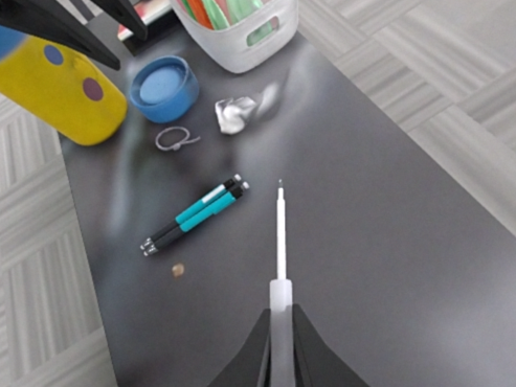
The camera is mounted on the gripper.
the pale green packet @ 248,1 vs the crumpled white tissue nearest fingers - The crumpled white tissue
sideways move to the teal writing instrument @ 228,185 - Left 0.058 m
forward distance from the jaw tips along the gripper's axis to the teal writing instrument @ 228,185 - 0.200 m
viewer distance to the blue round lid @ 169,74 - 0.347 m
